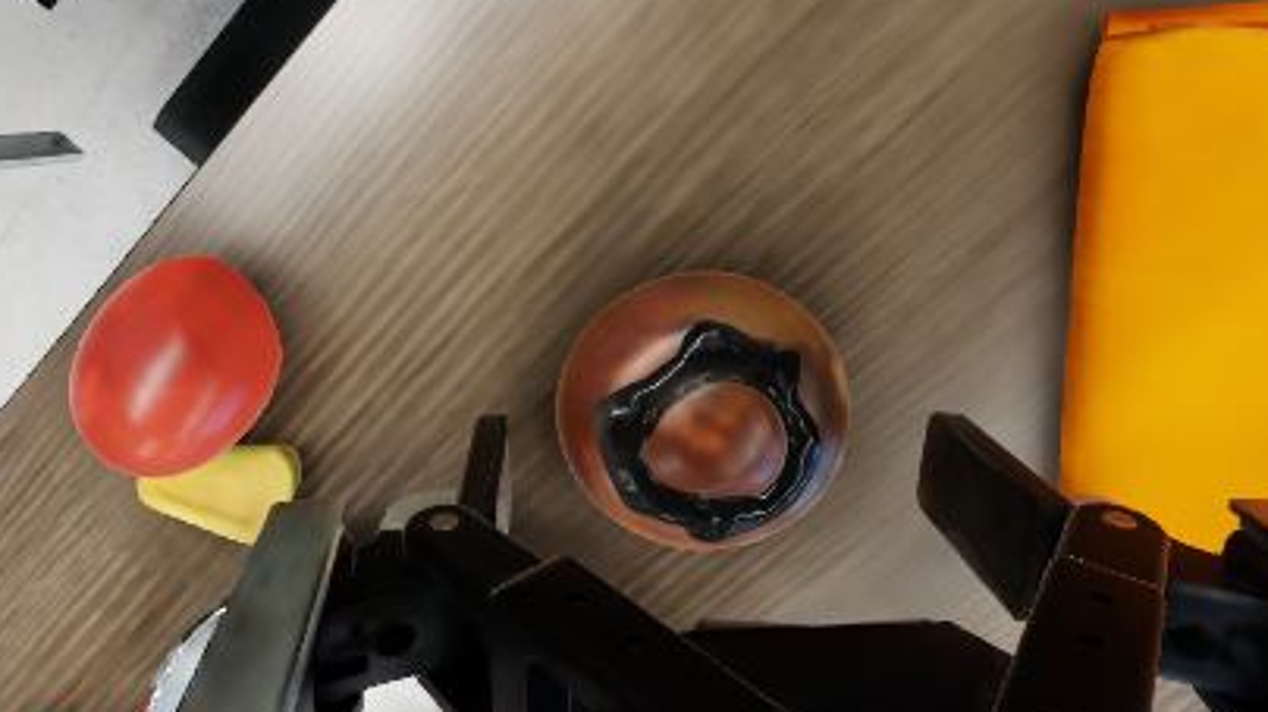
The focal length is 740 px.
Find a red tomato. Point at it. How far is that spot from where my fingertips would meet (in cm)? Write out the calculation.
Where the fingertips would meet: at (705, 427), depth ~ 16.9 cm
Red tomato: at (171, 393), depth ~ 14.2 cm
Forward = object depth - fingertip depth = 14.2 - 16.9 = -2.7 cm
Right of the fingertips ~ -10.8 cm
Down from the fingertips ~ -1.2 cm
Straight-line distance = sqrt(forward**2 + right**2 + down**2) = sqrt((-2.7)**2 + (-10.8)**2 + (-1.2)**2) = 11.2 cm
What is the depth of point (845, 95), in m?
0.163
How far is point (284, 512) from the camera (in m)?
0.106
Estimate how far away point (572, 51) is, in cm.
16.1
